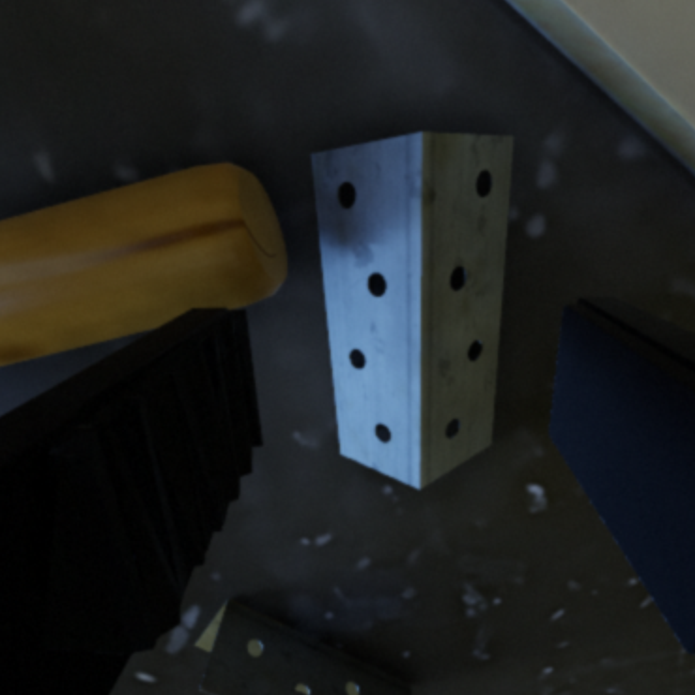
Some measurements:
Operator: Distance of the point at x=596, y=393 from the lens? Roughly is fine. Write numbers in words.
Robot: Six centimetres
Operator: Quick one: depth of the metal angle bracket at x=429, y=200? Roughly is fine. Write numbers in words.
Robot: Nine centimetres
Operator: How far off is the point at x=596, y=393 from the metal angle bracket at x=429, y=200? Roughly is fine. Write numbers in words.
Robot: Five centimetres
Operator: Which is the more faraway one, the point at x=504, y=496 or the point at x=543, y=260?
Robot: The point at x=504, y=496
Operator: What is the direct line distance between the point at x=423, y=23 and the point at x=359, y=188? Roughly is fine. Write numbers in words.
Robot: Four centimetres
